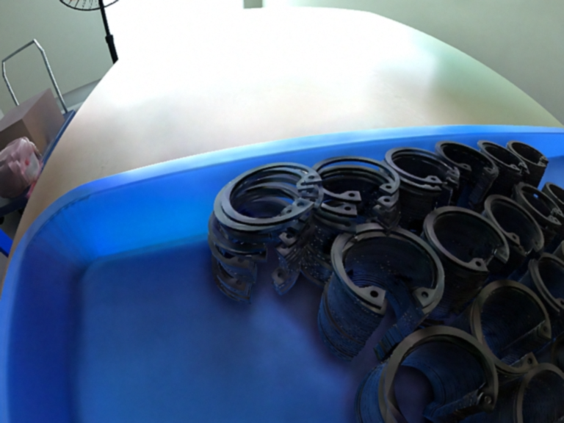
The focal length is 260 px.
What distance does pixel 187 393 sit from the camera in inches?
2.88

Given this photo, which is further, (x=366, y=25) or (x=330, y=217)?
(x=366, y=25)

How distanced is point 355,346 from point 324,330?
14 mm

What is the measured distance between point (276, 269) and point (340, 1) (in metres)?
1.49

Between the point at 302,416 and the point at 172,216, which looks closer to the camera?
the point at 302,416

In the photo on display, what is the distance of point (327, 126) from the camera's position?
0.18 metres

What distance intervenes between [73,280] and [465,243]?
7.23 inches

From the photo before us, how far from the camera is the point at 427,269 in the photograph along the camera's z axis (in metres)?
0.07

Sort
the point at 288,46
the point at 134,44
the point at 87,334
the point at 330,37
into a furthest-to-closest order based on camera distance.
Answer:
the point at 134,44
the point at 330,37
the point at 288,46
the point at 87,334

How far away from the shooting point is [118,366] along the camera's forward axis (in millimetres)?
76

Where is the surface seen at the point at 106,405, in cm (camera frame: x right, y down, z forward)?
(-7.0, 7.7, 6.4)

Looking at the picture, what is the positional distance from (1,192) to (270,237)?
170.4cm

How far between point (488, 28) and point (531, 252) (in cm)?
75.5

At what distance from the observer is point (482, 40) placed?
1.459 ft

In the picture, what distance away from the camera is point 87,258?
10.2 centimetres

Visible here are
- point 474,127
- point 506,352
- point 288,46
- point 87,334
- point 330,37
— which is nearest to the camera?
point 506,352

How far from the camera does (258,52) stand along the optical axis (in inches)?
11.86

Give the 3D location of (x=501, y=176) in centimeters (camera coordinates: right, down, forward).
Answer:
(11.7, -1.9, 10.1)

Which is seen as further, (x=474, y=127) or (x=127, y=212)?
(x=474, y=127)

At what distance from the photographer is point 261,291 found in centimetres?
10.0

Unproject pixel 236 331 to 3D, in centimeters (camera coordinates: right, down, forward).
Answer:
(-1.7, 4.5, 9.0)

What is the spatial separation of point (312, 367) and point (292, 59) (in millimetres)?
313

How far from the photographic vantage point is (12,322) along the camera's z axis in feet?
0.17
